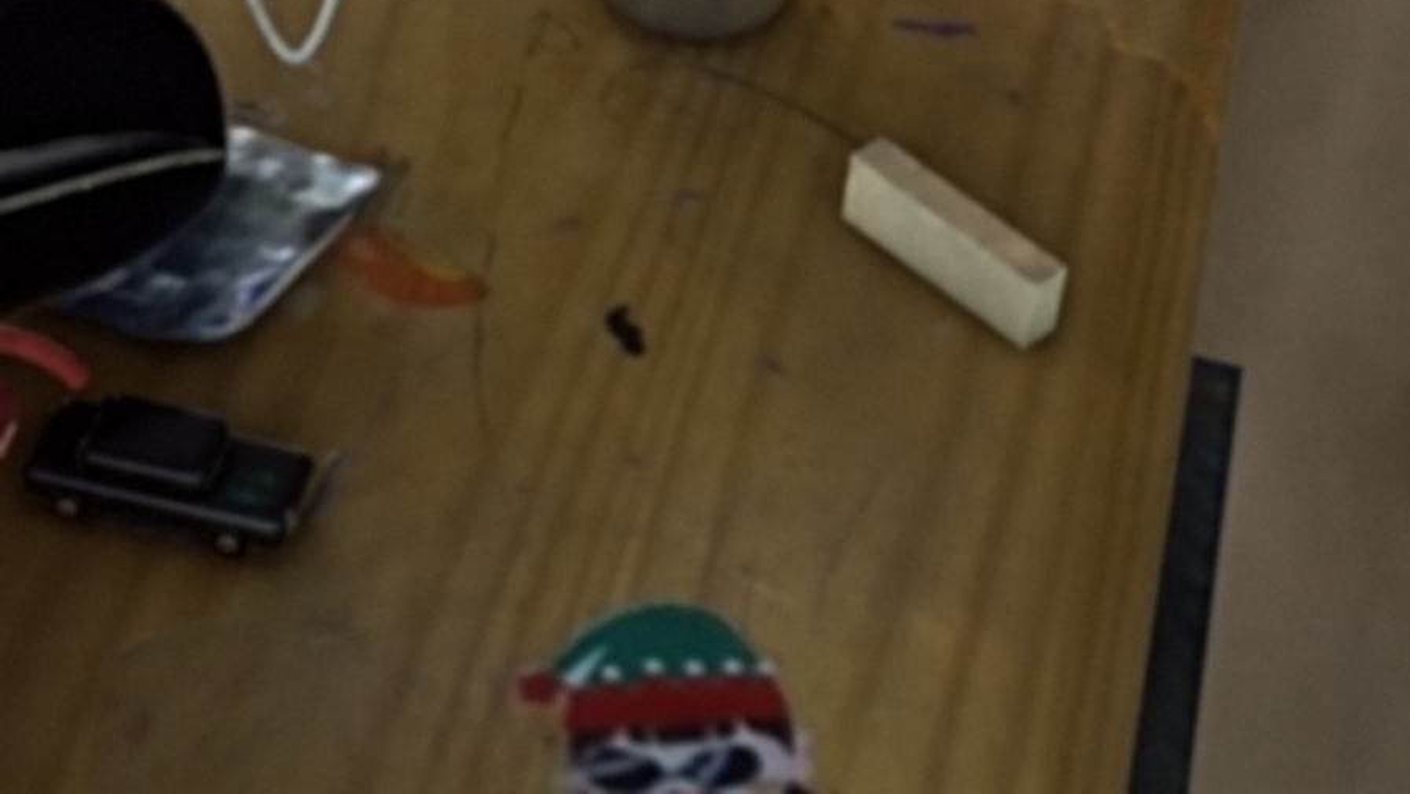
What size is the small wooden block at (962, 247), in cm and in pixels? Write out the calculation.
Actual size ≈ 7.8 cm
Edges: (850, 166), (1056, 316)
Size in the image = √((1056 − 850)² + (316 − 166)²) = 255 px
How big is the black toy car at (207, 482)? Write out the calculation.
Actual size ≈ 7.4 cm
Edges: (31, 442), (304, 505)
Size in the image = √((304 − 31)² + (505 − 442)²) = 280 px
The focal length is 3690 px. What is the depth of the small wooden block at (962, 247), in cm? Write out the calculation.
Distance from the camera = focal length × actual size ÷ size in the image = 3690 × 7.8 ÷ 255 = 112.9 cm
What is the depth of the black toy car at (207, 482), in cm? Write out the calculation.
Distance from the camera = focal length × actual size ÷ size in the image = 3690 × 7.4 ÷ 280 = 97.5 cm
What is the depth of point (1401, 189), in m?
2.736
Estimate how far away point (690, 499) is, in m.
1.019
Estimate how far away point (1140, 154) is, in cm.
116.4
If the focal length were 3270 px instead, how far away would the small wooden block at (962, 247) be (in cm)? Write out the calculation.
Distance from the camera = focal length × actual size ÷ size in the image = 3270 × 7.8 ÷ 255 = 100.0 cm
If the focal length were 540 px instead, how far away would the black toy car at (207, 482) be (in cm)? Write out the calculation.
Distance from the camera = focal length × actual size ÷ size in the image = 540 × 7.4 ÷ 280 = 14.3 cm
